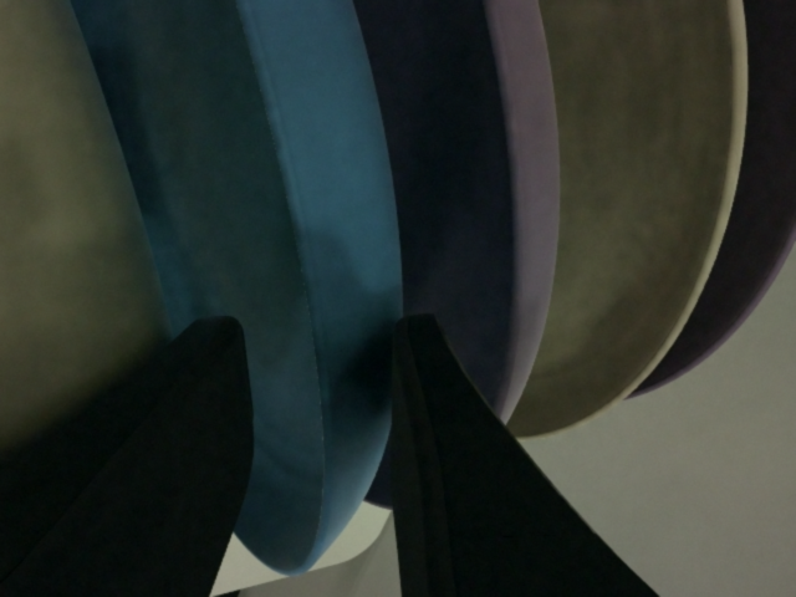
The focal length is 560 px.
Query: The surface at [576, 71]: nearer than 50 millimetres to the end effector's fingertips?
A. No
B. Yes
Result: A. No
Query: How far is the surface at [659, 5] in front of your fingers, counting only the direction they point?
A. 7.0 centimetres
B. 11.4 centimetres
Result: A. 7.0 centimetres
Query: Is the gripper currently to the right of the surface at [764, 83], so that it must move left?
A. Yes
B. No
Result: B. No
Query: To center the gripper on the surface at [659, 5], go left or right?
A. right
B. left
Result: A. right
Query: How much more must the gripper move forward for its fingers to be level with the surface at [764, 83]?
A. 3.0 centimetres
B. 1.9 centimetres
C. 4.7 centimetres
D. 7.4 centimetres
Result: D. 7.4 centimetres
